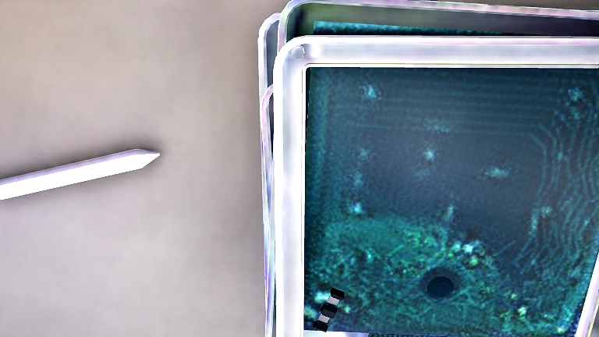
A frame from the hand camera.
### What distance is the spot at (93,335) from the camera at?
22.9 centimetres

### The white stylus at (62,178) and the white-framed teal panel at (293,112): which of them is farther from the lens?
The white stylus

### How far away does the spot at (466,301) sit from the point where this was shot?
15.9 centimetres

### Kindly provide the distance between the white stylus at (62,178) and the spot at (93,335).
8.3 centimetres

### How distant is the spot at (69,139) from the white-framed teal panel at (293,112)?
11.8 centimetres

